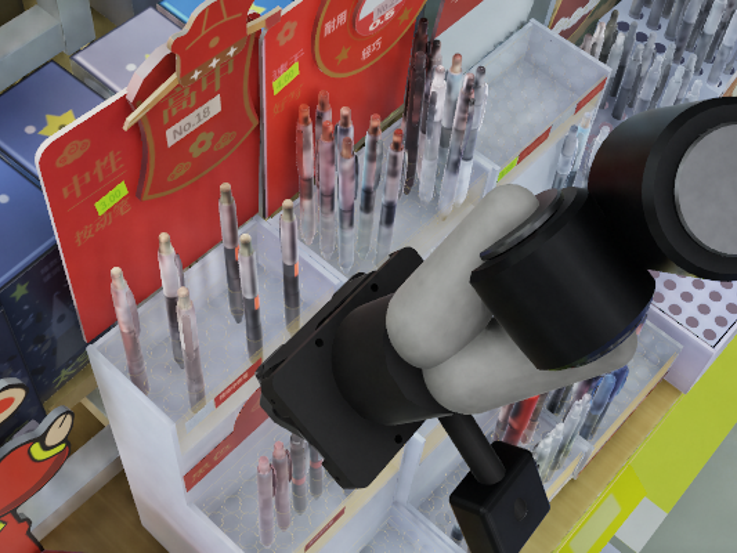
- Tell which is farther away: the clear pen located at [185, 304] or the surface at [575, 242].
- The clear pen located at [185, 304].
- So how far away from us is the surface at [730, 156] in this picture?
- Around 35.3 centimetres.
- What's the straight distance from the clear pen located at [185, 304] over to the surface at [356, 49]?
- Around 20.1 centimetres.
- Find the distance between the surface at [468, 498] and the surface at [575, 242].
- Around 14.8 centimetres.
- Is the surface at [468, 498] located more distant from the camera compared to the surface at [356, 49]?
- No.
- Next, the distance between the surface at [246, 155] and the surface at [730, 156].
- Around 35.7 centimetres.
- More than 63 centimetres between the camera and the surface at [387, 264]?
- No.
